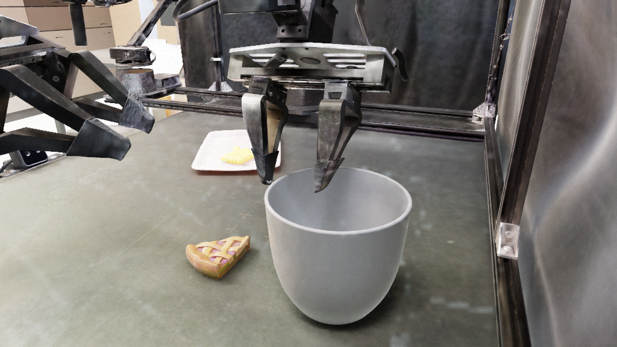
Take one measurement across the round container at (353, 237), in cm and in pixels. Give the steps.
Physical size ≈ 10.9 cm
Edge pixels: (271, 248), (404, 242)
Apparent size = √((404 - 271)² + (248 - 242)²) = 133 px
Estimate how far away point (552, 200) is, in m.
0.402
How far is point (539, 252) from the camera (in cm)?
38.8
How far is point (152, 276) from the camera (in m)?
0.422
